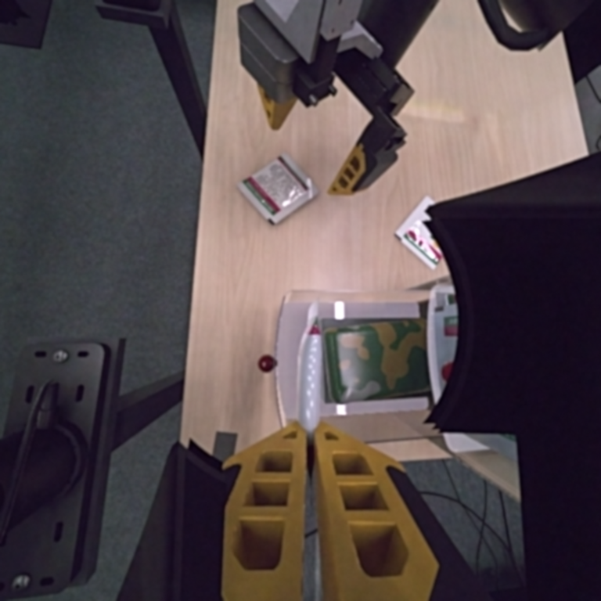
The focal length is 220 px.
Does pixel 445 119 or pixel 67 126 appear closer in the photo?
pixel 445 119

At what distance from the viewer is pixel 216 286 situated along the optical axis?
251mm

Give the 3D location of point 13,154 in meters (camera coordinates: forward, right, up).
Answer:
(0.879, -1.160, 0.590)

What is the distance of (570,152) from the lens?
354mm

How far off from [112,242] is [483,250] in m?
1.178

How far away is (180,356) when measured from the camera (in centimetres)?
84.5

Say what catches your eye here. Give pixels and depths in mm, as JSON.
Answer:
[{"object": "camouflage container", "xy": [397, 354], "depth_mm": 195}]

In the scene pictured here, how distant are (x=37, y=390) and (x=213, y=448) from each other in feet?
0.542

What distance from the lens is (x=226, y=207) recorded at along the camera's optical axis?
10.49 inches

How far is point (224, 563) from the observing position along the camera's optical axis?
0.137 ft

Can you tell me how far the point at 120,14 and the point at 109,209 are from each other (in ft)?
2.717

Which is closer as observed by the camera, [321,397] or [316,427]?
[316,427]

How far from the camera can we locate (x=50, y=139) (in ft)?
2.974

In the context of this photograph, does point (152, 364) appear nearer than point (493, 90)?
No

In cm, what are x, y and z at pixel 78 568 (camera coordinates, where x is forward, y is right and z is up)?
(18.6, -19.0, -22.9)

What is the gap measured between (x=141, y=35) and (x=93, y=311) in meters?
1.319

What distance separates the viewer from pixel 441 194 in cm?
31.0

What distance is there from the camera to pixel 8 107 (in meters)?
0.904
